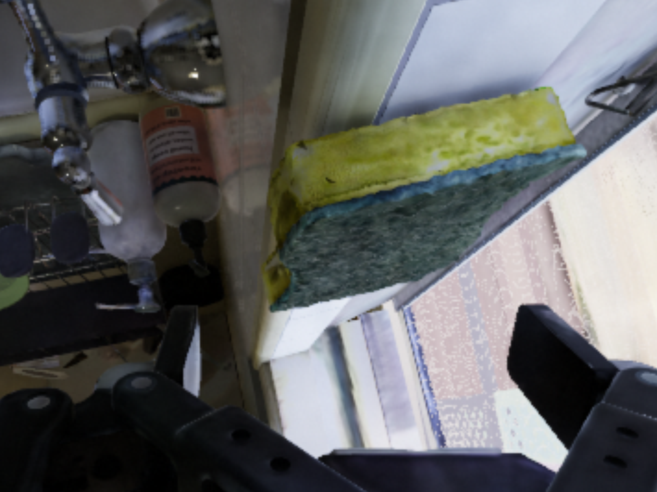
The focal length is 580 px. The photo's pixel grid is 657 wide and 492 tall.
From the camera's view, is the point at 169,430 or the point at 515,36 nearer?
the point at 169,430

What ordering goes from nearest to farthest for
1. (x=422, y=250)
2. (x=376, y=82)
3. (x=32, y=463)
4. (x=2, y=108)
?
(x=32, y=463) < (x=376, y=82) < (x=422, y=250) < (x=2, y=108)

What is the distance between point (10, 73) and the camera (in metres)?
0.57

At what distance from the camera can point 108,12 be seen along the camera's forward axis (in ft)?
1.97

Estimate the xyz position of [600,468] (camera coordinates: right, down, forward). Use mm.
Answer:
(39, 32, 86)

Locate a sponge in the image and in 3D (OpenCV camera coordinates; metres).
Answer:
(395, 222), at (0.017, -0.006, 0.164)

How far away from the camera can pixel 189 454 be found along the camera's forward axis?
88mm

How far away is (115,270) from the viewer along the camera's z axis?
108.6 centimetres

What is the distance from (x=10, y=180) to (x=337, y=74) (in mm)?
613

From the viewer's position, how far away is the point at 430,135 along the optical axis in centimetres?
15.1

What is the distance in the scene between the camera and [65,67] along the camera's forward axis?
30.9cm

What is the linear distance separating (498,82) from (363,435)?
55.1 centimetres

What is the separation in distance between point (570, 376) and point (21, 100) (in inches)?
23.46

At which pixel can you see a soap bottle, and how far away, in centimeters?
(173, 126), 57.8 centimeters

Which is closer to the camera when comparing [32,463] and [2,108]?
[32,463]

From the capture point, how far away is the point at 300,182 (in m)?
0.14

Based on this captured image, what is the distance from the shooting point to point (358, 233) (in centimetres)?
16.1

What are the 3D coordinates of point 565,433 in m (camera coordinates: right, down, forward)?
(0.053, 0.043, 0.137)

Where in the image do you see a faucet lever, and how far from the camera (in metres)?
[100, 208], 0.340 metres
